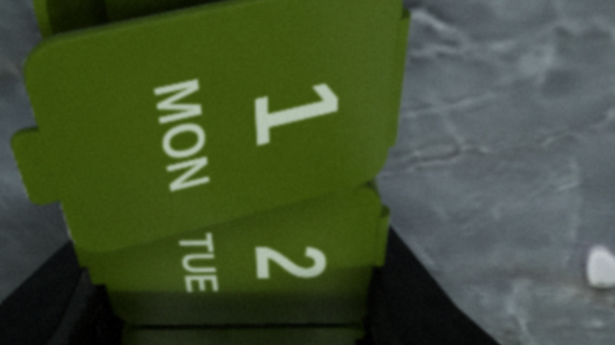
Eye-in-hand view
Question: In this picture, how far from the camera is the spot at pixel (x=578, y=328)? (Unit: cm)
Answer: 18.2 cm.

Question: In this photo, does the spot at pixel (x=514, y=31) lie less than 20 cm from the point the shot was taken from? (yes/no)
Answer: Yes.

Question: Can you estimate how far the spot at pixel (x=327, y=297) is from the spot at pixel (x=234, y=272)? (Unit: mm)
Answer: 15 mm.

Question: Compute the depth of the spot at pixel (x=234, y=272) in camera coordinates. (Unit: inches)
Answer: 4.4 in.

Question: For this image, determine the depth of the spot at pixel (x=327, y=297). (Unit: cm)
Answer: 11.7 cm.

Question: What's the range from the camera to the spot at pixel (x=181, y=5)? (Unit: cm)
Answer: 11.0 cm.

